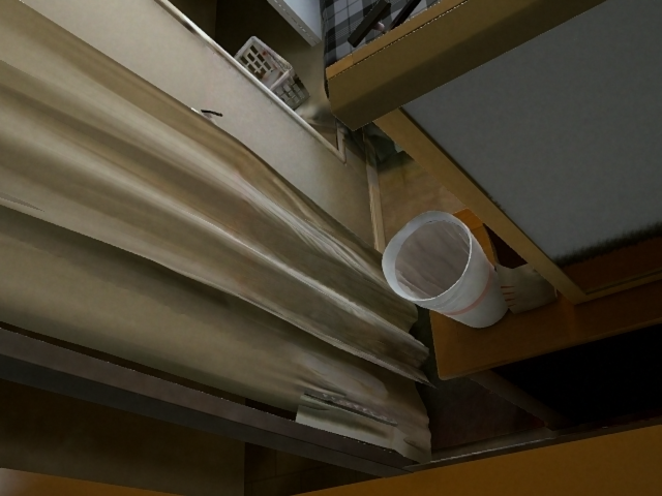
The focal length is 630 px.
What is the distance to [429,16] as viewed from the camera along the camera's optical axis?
0.74 metres

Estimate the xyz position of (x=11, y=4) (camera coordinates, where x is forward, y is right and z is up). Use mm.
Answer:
(1581, -796, 607)

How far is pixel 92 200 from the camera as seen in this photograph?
1534 mm

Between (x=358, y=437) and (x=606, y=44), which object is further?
(x=358, y=437)

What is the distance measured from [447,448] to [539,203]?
171.5 cm

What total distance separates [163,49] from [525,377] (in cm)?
164.5

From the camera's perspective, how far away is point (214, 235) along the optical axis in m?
1.80

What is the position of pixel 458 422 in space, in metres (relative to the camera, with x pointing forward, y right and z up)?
(2.612, 0.526, -0.718)

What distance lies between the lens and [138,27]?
2182 mm

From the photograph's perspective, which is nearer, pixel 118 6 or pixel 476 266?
pixel 476 266

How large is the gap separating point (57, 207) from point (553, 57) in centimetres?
111.9

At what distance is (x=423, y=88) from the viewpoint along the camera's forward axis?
2.487 feet

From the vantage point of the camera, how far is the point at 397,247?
162.4 centimetres

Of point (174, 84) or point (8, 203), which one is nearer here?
point (8, 203)

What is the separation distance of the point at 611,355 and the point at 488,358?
34.0 cm

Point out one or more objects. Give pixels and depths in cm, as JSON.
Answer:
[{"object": "white trash bin", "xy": [458, 270], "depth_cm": 177.2}]

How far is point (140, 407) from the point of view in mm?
1723

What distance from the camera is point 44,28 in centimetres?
163.9
